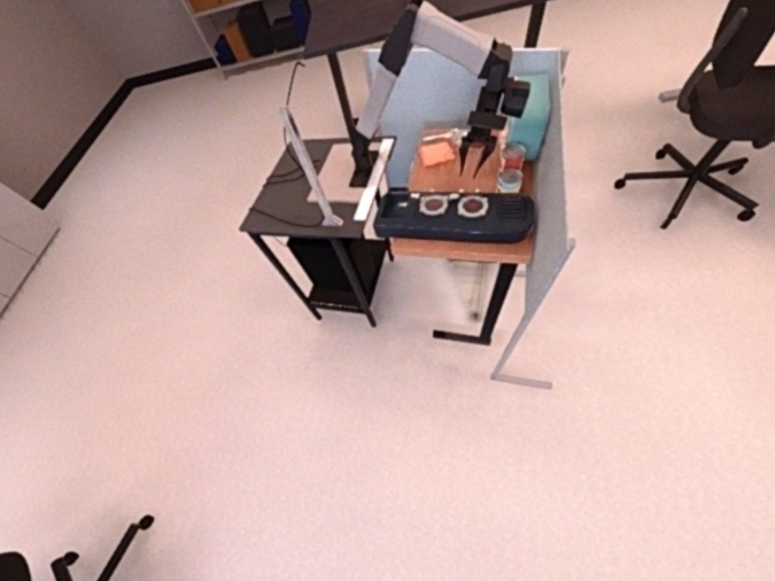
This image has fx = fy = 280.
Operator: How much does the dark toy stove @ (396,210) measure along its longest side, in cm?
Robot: 44.6
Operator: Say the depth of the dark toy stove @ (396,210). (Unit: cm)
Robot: 90.2
